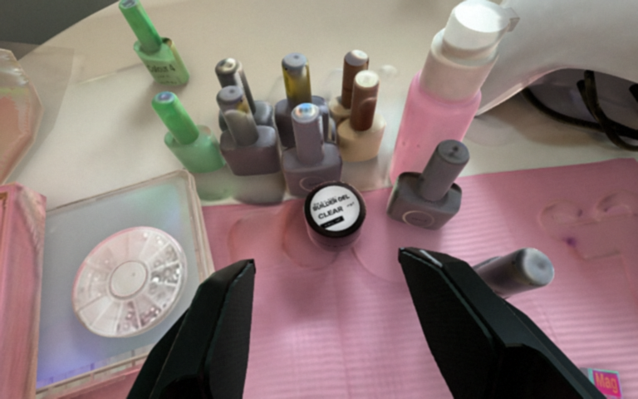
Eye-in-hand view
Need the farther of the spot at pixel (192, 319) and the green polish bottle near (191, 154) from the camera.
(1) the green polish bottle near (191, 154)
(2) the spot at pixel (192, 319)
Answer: (1) the green polish bottle near (191, 154)
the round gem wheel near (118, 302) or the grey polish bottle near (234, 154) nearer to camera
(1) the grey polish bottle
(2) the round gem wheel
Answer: (2) the round gem wheel
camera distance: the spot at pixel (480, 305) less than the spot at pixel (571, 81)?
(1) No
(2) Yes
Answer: (2) Yes
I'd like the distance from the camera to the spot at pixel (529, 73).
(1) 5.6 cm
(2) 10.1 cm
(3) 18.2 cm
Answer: (3) 18.2 cm
